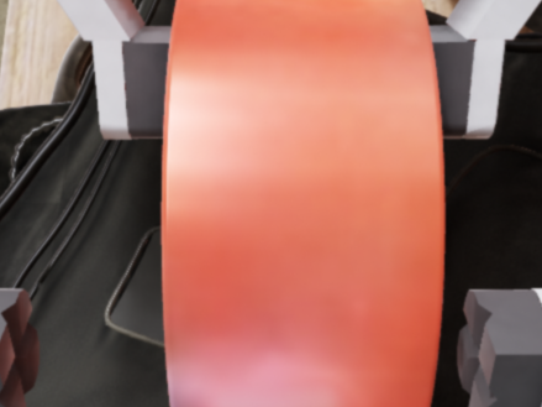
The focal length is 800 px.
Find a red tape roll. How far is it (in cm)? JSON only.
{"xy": [336, 360], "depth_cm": 11.7}
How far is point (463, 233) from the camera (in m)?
0.290
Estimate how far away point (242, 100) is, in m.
0.116
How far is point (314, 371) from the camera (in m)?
0.118
